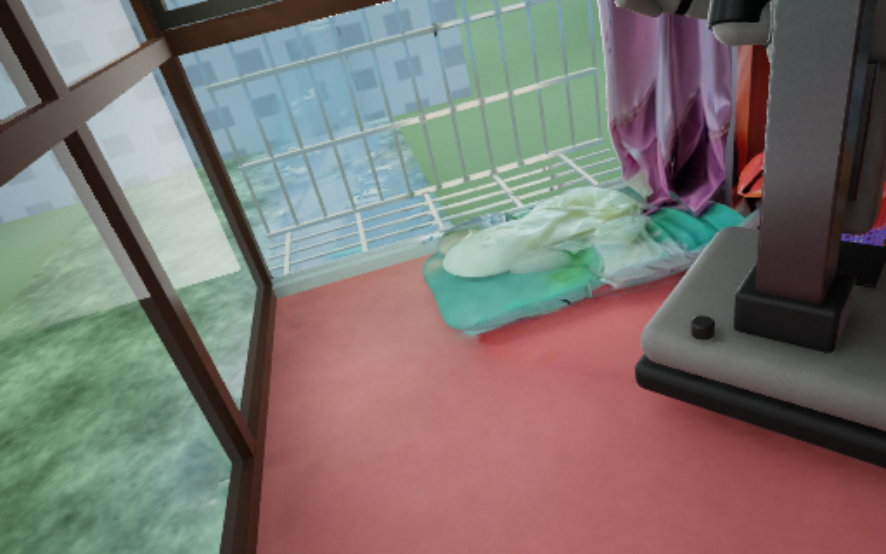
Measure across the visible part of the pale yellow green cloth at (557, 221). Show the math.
True size ≈ 59.9 cm
Edges: (445, 270), (622, 193)
Apparent size = √((622 - 445)² + (270 - 193)²) = 193 px
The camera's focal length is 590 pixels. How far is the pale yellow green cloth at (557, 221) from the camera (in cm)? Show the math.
Distance = focal length · true size / apparent size = 590 · 59.9 / 193 = 183.1 cm
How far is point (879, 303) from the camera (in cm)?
105.7
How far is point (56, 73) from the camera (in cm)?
90.8
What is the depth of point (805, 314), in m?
0.972
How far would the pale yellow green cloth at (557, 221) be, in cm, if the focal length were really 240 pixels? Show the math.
Distance = focal length · true size / apparent size = 240 · 59.9 / 193 = 74.5 cm
